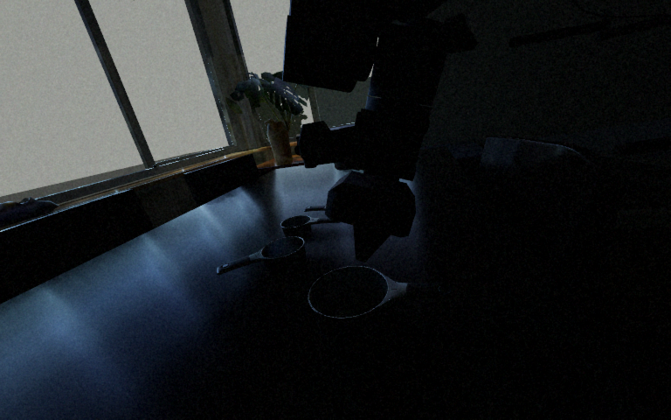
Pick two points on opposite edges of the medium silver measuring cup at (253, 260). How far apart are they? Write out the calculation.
True size ≈ 13.6 cm
Endpoints: (217, 267), (305, 252)
Size in pixels = √((305 - 217)² + (267 - 252)²) = 89 px
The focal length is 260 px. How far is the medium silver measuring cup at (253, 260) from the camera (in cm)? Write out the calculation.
Depth = focal length × true size / size in pixels = 260 × 13.6 / 89 = 39.7 cm
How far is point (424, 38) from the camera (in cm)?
19.0
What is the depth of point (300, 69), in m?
0.189
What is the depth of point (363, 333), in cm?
25.1
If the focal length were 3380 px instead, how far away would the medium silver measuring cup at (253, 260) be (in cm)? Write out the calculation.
Depth = focal length × true size / size in pixels = 3380 × 13.6 / 89 = 516.5 cm
